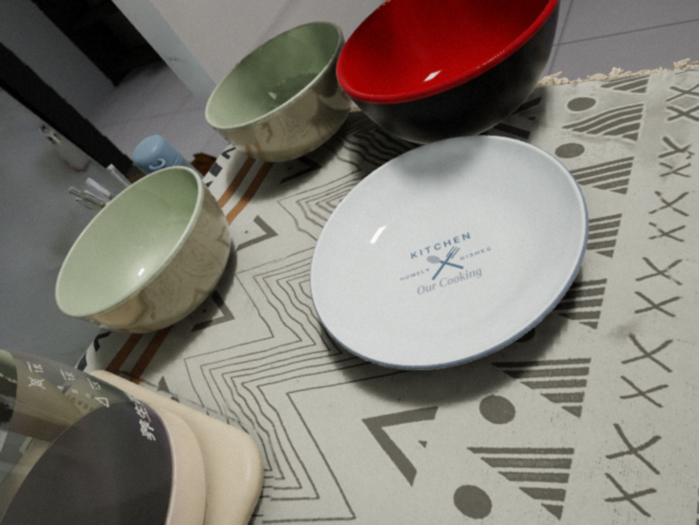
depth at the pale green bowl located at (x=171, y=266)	31.9 cm
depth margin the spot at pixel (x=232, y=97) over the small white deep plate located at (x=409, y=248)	16.0 cm
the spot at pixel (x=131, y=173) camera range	98.0 cm
